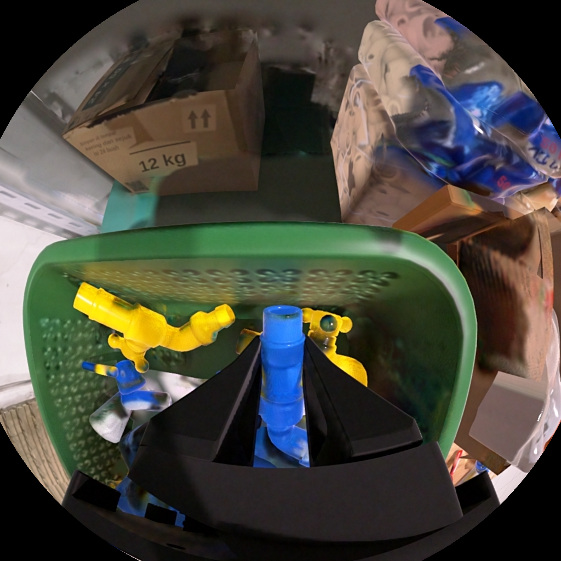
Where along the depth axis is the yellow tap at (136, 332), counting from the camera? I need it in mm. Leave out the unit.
117
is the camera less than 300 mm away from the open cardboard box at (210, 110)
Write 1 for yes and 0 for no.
1
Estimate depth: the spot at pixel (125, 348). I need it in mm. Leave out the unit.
128
